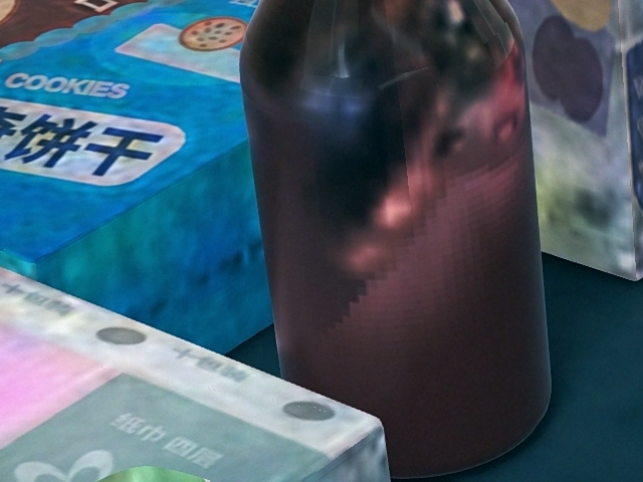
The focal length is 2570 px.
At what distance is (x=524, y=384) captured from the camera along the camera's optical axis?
1.739 ft

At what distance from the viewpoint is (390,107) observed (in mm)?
488

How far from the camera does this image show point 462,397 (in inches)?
20.50

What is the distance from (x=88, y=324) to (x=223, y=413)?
47 millimetres

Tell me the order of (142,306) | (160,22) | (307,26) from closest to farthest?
(307,26), (142,306), (160,22)

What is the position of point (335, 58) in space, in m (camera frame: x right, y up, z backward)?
(0.003, 0.035, -0.488)

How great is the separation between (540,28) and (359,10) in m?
0.099

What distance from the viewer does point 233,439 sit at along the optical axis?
18.44 inches

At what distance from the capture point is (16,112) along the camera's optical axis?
59.5 centimetres

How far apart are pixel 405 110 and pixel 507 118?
25mm

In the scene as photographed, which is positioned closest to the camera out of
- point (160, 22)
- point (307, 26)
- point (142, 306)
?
point (307, 26)

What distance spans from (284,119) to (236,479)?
0.254 ft

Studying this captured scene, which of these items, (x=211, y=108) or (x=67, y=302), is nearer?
(x=67, y=302)

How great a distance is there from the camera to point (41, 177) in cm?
56.5

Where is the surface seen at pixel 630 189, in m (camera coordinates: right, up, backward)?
(0.070, 0.012, -0.580)

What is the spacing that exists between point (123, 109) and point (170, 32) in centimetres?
4.2

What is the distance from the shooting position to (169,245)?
0.560 metres

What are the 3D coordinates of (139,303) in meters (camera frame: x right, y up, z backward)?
(-0.040, -0.014, -0.558)

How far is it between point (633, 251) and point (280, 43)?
128mm

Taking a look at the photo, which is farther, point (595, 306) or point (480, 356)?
point (595, 306)

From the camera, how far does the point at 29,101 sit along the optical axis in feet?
1.967

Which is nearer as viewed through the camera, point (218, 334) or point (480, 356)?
point (480, 356)

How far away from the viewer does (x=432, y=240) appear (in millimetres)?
502
